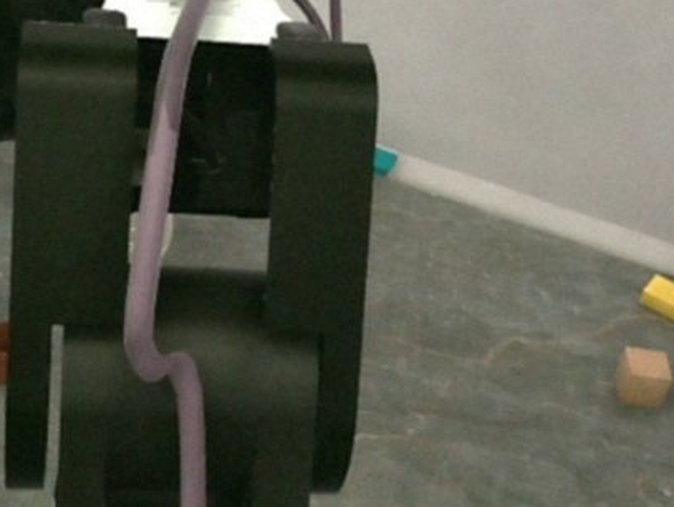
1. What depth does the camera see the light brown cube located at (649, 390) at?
approximately 932 millimetres
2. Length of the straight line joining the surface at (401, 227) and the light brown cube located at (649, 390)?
approximately 231 millimetres
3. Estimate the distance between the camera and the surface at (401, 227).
approximately 1056 millimetres
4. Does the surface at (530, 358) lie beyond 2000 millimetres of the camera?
no
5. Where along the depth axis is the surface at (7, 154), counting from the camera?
approximately 1051 millimetres
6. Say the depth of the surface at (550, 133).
approximately 1082 millimetres
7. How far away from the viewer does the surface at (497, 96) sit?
approximately 1081 millimetres
